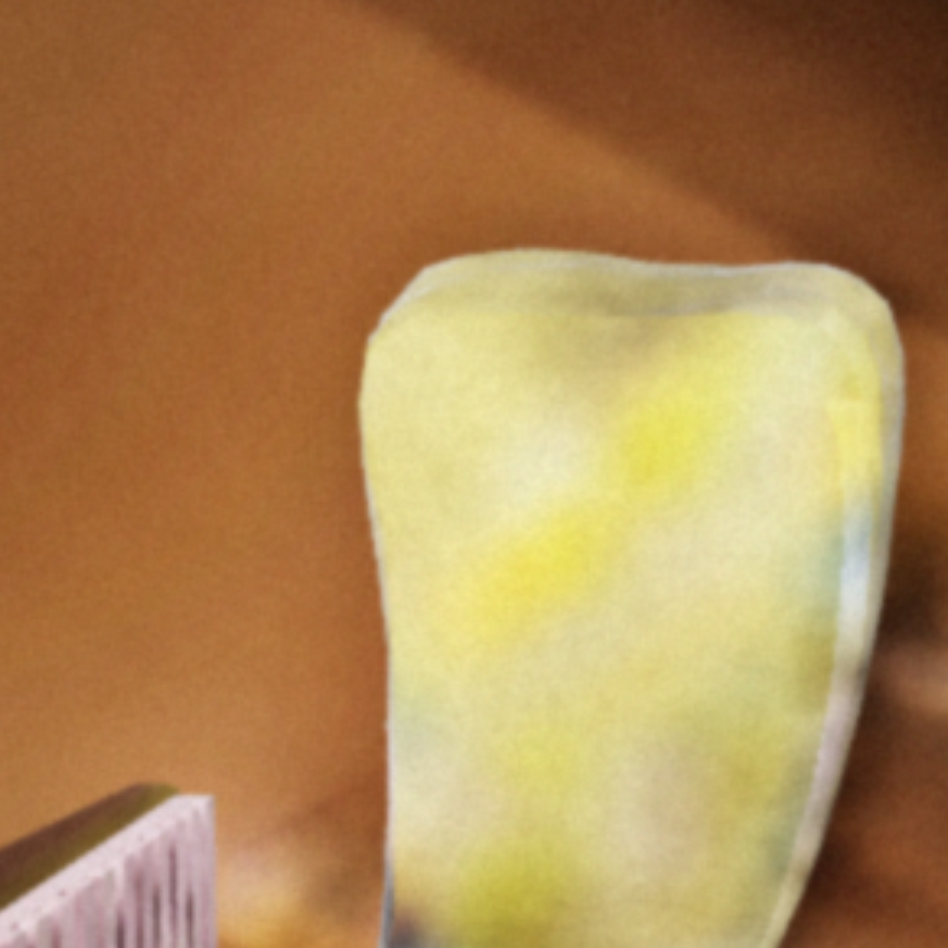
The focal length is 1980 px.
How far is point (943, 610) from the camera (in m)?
0.257
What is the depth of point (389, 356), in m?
0.219
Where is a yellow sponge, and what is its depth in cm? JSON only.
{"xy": [633, 640], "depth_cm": 22.9}
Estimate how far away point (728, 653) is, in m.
0.229
